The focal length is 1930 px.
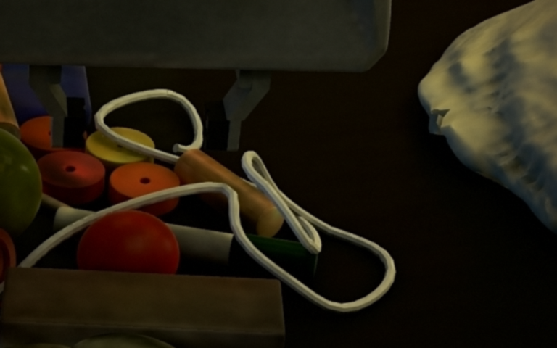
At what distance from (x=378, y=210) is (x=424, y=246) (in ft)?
0.12

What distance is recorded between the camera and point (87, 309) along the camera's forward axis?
85.0 centimetres

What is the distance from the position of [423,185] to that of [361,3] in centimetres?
23.0

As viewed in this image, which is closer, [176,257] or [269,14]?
[269,14]

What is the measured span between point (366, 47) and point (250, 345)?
5.59 inches

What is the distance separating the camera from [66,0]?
79.5 cm

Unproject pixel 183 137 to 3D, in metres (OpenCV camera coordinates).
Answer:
(-0.051, -0.020, 1.041)

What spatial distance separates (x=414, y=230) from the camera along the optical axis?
98.4cm

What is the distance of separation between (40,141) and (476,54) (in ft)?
0.82

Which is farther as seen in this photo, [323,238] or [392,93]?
[392,93]

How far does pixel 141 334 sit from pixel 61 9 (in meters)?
0.15

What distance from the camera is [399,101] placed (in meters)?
1.10

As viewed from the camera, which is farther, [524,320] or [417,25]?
[417,25]

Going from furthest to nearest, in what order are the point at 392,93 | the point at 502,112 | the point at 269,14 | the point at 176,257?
the point at 392,93, the point at 502,112, the point at 176,257, the point at 269,14

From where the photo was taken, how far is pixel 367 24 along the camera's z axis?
81.6cm

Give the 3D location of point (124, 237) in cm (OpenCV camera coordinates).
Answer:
(-7.1, 2.9, 88.3)

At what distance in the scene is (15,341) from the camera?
0.84 metres

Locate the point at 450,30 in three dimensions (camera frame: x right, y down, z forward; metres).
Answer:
(0.105, -0.088, 1.179)

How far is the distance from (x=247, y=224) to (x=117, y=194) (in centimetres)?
6.9

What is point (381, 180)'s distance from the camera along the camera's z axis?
1.02 m

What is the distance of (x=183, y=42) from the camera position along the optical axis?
0.81 m

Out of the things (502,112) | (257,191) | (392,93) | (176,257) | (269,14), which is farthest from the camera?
(392,93)

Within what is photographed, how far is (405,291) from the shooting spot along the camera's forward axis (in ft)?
3.08
